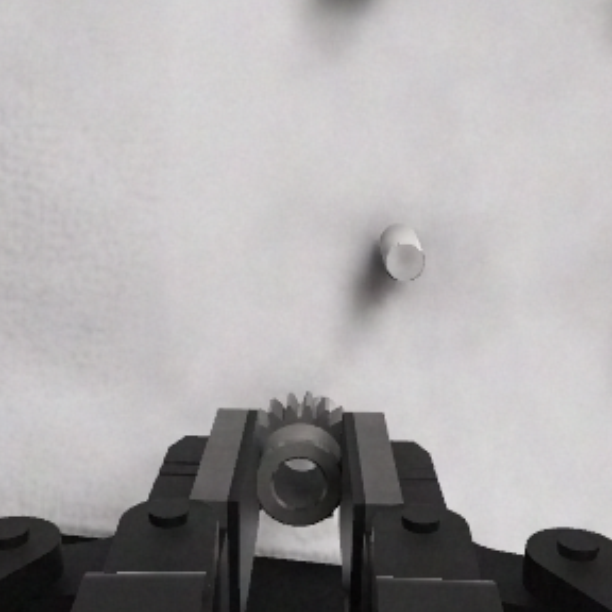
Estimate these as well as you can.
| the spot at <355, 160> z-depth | 7.6 in |
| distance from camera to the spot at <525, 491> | 8.2 in |
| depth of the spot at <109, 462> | 8.3 in |
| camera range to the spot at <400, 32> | 7.3 in |
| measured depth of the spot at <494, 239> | 7.7 in |
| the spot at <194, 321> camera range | 7.9 in |
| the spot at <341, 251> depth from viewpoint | 7.7 in |
